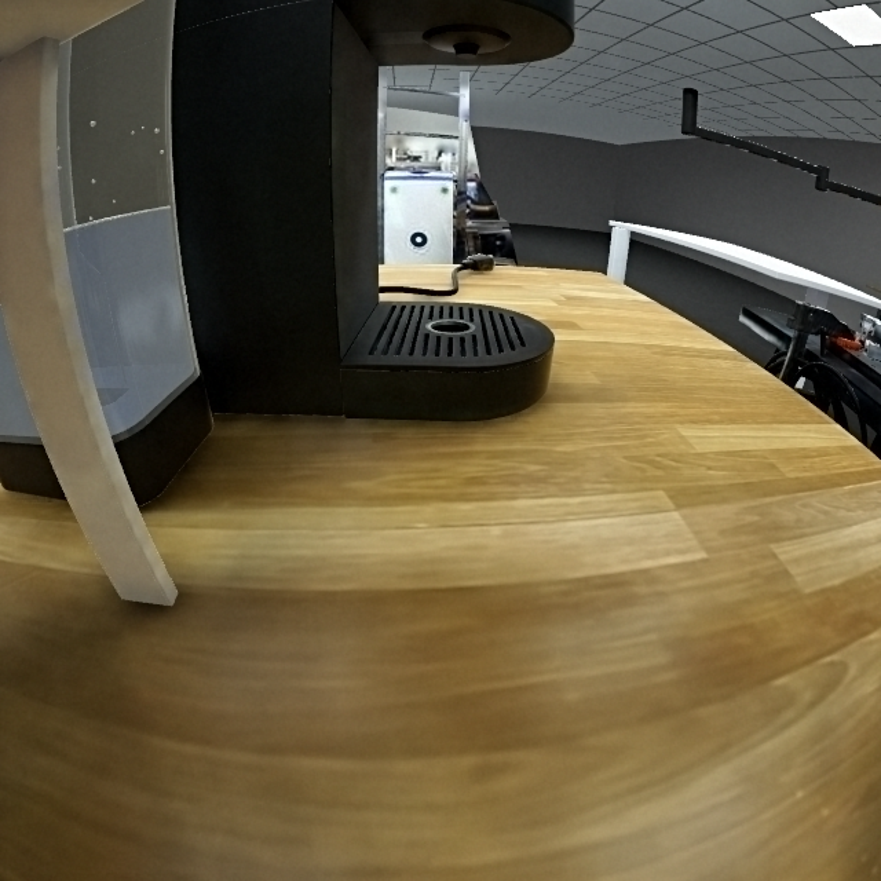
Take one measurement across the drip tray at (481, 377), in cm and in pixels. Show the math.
True size ≈ 10.6 cm
Edges: (342, 361), (551, 361)
Size in pixels = 551 − 342 = 209 px
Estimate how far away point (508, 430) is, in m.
0.214
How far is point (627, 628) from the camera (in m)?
0.117
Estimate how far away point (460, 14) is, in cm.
13.5
